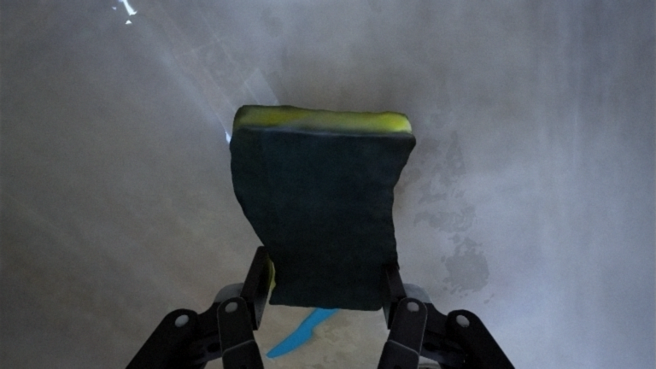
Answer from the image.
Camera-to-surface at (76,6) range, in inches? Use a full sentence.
The surface at (76,6) sits 5.0 inches from the camera.
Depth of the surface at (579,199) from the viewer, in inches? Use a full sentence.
The range from the camera to the surface at (579,199) is 7.4 inches.
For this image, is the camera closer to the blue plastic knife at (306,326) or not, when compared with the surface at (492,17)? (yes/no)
no
